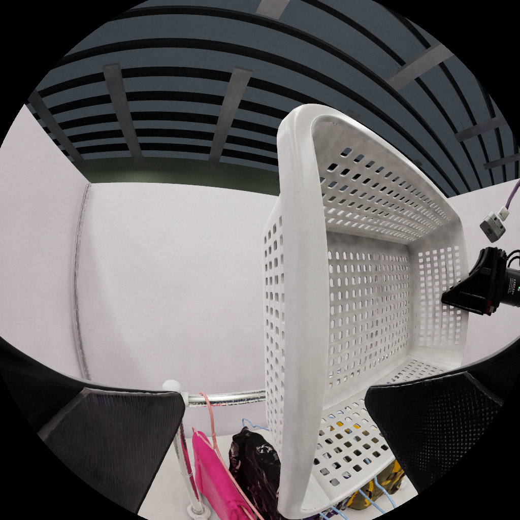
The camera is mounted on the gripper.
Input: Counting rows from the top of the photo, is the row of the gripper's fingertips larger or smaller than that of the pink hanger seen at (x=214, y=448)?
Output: smaller
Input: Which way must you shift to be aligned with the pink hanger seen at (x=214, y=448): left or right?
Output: left
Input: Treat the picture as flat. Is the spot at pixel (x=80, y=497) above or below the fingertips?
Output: below
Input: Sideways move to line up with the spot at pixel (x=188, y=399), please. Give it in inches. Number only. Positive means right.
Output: -4.1
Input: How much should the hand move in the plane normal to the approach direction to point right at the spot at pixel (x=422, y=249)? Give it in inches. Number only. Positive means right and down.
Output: [10.6, -2.1]
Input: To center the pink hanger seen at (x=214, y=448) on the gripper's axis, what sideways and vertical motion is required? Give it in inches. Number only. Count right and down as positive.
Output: [-3.0, 9.1]
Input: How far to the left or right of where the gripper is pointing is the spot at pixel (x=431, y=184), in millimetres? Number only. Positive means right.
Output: 152
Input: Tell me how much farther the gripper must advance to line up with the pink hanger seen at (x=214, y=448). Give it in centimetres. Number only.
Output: 9.2
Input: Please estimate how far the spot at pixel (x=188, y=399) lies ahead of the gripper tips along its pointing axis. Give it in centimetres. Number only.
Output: 11.9
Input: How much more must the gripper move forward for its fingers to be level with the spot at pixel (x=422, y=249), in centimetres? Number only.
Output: 19.0
